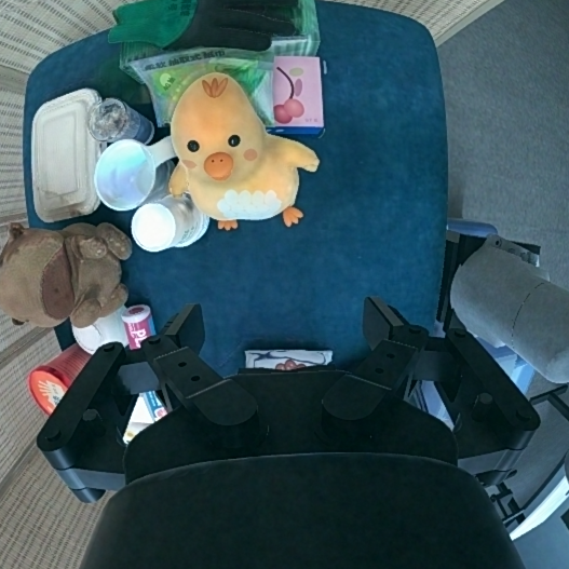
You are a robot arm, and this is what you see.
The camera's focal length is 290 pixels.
A straight line from the brown capybara plush located at (45, 263) to pixel (310, 136) would be 34.8 centimeters long.
Between pixel (310, 136) and the brown capybara plush located at (45, 263), the object deeper in the scene is pixel (310, 136).
The depth at pixel (514, 422) is 5.2 centimeters.
The z-distance from the camera to pixel (428, 76) is 32.3 centimeters.
Relative to the camera, pixel (117, 151) is deeper than pixel (11, 243) by 6.9 centimeters.
The estimated depth of the yellow plush toy located at (217, 139) from the camera is 23.6 centimeters.
In camera coordinates, pixel (171, 275) has a depth of 40.4 centimeters.
